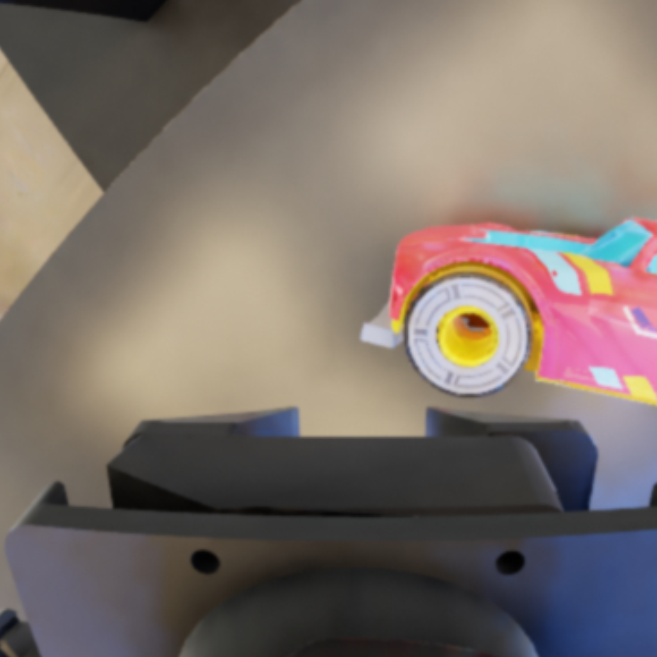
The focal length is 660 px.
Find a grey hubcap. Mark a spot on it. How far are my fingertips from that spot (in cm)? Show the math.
Where the fingertips would meet: pixel (362, 429), depth ≈ 18.8 cm
Grey hubcap: pixel (423, 321), depth ≈ 21.5 cm
Forward = object depth − fingertip depth = 21.5 − 18.8 = 2.7 cm
Right of the fingertips ≈ 2.0 cm
Down from the fingertips ≈ -3.2 cm
Distance = √(forward² + right² + down²) = √(2.7² + 2.0² + (-3.2)²) = 4.6 cm
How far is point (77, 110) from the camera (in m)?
0.899
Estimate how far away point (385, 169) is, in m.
0.307
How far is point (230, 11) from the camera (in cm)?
79.5
